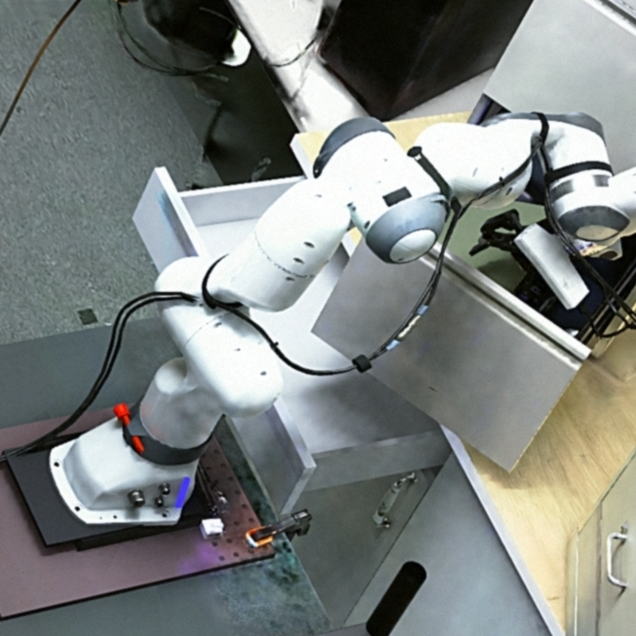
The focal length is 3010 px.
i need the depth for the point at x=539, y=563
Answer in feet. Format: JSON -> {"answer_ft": 15.0}
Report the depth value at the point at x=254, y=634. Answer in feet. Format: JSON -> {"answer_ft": 14.4}
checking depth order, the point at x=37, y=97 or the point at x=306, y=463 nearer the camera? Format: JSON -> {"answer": "point at x=306, y=463"}
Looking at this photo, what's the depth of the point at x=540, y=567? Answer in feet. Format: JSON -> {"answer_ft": 15.0}
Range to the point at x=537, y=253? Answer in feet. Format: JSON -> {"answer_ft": 14.4}
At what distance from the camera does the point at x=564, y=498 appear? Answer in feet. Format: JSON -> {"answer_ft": 15.3}
